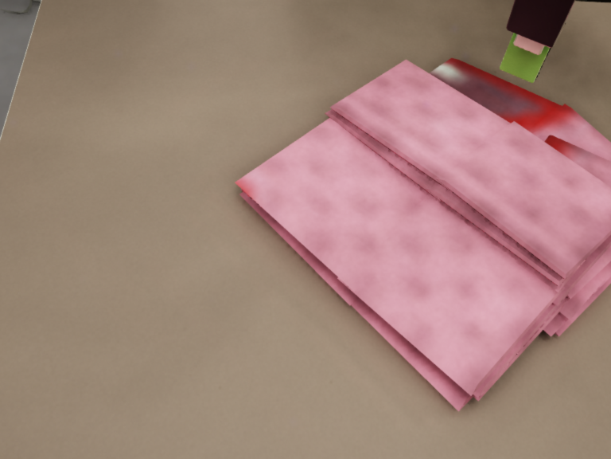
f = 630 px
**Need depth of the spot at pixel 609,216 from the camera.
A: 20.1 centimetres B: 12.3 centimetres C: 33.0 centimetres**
C: 33.0 centimetres

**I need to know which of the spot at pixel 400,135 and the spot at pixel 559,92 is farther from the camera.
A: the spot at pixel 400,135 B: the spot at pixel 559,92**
B: the spot at pixel 559,92

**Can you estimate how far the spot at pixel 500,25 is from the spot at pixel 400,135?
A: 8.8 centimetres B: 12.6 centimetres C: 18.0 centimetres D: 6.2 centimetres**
C: 18.0 centimetres

